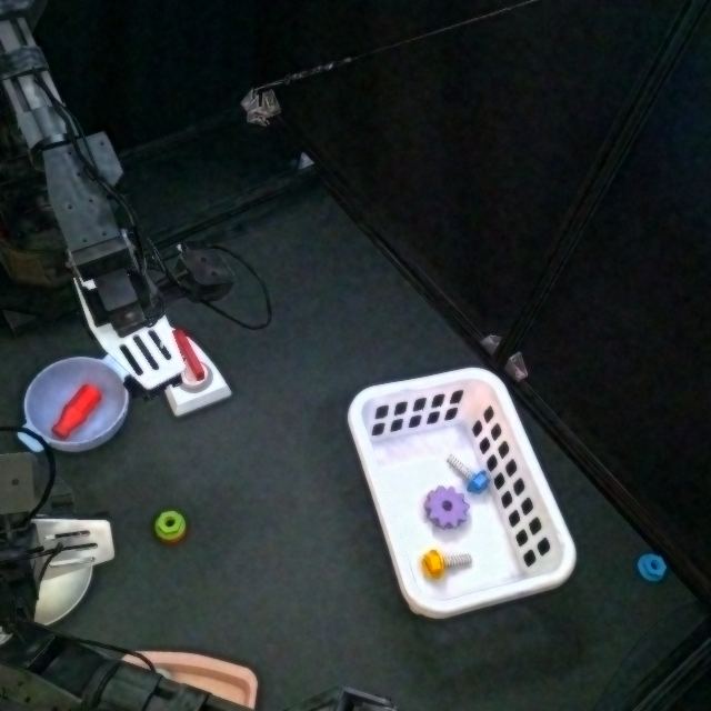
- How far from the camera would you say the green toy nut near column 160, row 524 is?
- It's roughly 0.934 meters from the lens.
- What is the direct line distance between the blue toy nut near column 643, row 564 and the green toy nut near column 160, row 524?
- Around 0.589 meters.
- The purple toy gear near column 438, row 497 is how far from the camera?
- It's about 0.989 meters away.
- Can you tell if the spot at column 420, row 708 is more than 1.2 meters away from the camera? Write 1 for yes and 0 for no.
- 0
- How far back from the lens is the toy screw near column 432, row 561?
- Close to 0.944 meters.
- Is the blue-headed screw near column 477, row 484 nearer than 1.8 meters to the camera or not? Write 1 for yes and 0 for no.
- 1
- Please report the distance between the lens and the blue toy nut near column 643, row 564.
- The blue toy nut near column 643, row 564 sits about 1.008 meters away.
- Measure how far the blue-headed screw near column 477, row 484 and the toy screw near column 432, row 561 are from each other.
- ~0.118 meters
